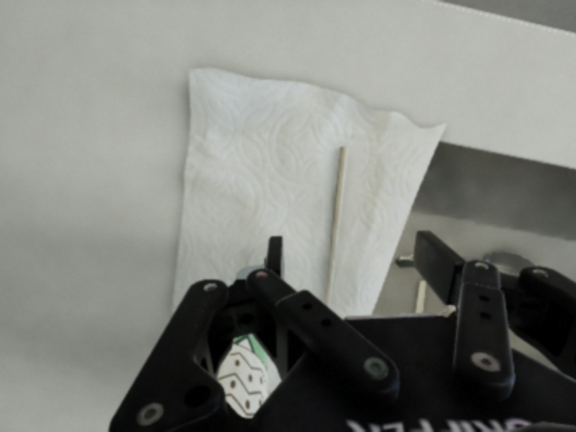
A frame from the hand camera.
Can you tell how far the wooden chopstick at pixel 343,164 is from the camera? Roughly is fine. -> 22 centimeters
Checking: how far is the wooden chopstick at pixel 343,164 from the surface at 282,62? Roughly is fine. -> 8 centimeters
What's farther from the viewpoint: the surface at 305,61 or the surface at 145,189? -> the surface at 145,189
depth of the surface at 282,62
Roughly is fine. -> 21 centimeters
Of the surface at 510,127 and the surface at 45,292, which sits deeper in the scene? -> the surface at 45,292
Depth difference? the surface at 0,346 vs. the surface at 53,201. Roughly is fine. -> 5 centimeters
